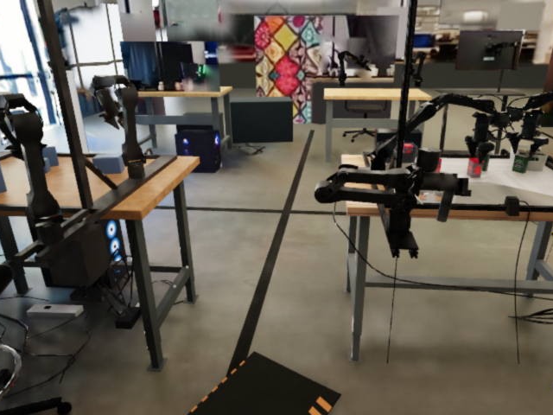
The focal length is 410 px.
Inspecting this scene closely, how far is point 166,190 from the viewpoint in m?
1.799

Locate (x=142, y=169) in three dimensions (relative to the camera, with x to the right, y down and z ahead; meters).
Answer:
(-0.594, -0.170, 1.845)

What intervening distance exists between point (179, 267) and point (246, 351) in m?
0.641

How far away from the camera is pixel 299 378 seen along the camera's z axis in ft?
6.104

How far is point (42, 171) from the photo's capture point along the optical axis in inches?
47.88

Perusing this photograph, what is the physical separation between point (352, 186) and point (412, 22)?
28.06 inches

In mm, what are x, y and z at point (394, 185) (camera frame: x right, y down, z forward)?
(364, -67, 1245)

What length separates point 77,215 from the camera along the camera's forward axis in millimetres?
1474

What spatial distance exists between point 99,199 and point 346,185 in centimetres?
101.9

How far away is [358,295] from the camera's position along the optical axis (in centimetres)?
180.6

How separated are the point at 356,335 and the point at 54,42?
1.652 m

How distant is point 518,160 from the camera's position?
75.17 inches

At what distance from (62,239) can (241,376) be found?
102.3cm

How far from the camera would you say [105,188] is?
5.870ft

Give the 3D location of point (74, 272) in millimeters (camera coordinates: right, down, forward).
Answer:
(-666, 216, 1386)

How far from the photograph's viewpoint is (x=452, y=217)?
5.078 feet

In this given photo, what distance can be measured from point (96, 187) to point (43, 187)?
23.05 inches

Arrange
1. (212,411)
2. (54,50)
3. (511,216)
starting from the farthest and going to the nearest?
1. (212,411)
2. (511,216)
3. (54,50)

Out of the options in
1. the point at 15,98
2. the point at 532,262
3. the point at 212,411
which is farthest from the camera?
the point at 532,262

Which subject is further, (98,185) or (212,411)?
(98,185)

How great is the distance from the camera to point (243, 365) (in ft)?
6.388

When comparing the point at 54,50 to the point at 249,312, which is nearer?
the point at 54,50

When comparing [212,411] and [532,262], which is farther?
[532,262]
